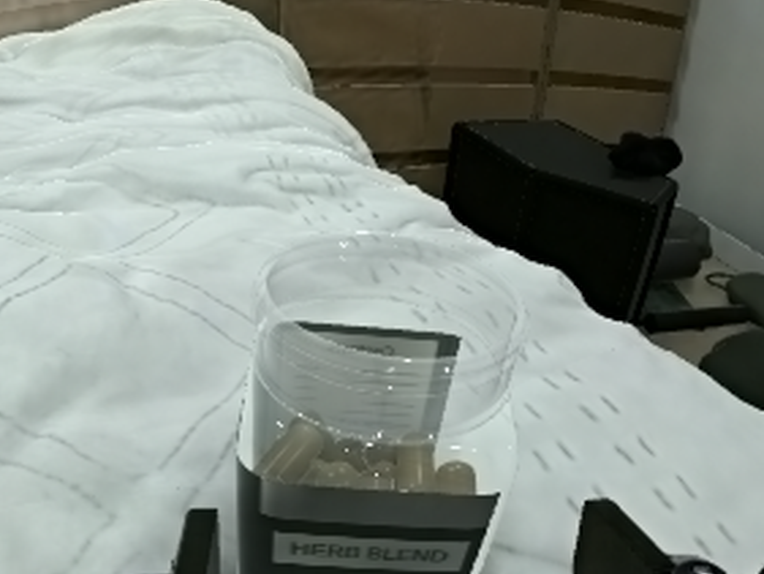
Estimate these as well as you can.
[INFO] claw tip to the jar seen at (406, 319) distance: 6.0 centimetres
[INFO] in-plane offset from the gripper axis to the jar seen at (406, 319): right by 0.8 centimetres, up by 4.4 centimetres
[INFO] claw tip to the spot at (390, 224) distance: 27.4 centimetres
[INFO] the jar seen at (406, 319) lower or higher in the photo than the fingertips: higher
